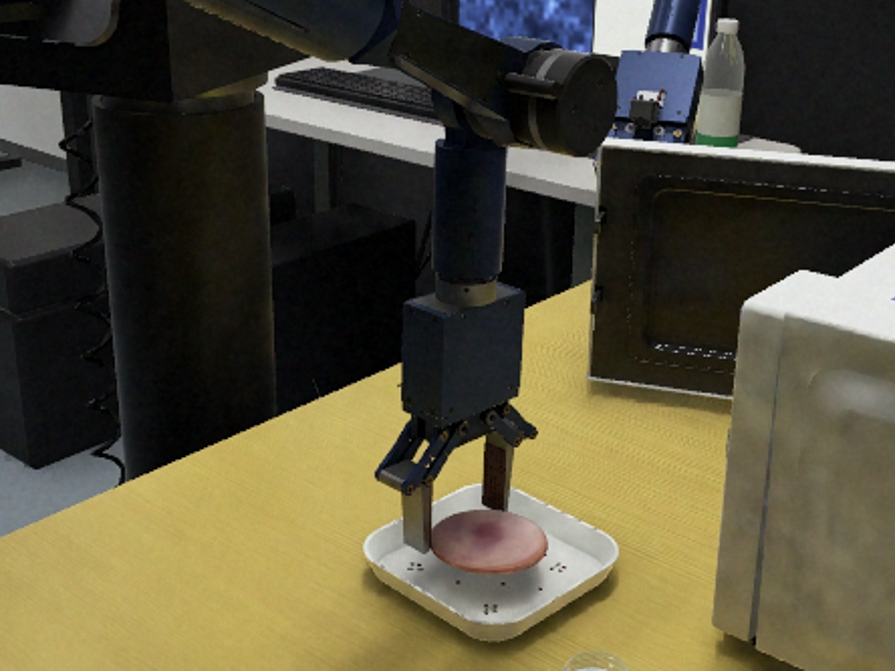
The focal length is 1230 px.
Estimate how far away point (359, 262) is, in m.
2.443
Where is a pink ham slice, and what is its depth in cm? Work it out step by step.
Pixel: (513, 539)
Opposite edges: (431, 542), (547, 542)
Size in pixels = 547 - 431 = 116 px
Real size ~ 8.4 cm
Depth = focal length * real size / size in pixels = 1230 * 8.4 / 116 = 89.1 cm
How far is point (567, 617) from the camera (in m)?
0.858
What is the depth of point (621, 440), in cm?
111.0
